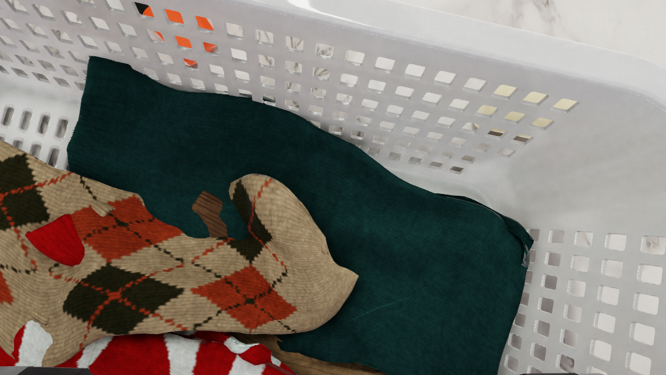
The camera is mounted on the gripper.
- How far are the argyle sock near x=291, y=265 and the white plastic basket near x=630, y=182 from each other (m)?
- Approx. 0.134 m
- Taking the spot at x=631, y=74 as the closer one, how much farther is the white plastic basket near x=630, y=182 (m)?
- Approx. 0.023 m
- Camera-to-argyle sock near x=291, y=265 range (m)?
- Approx. 0.197 m
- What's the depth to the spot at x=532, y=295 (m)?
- Approx. 0.198 m
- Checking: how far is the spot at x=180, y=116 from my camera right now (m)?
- Approx. 0.202 m
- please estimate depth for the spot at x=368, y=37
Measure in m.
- Approx. 0.141 m
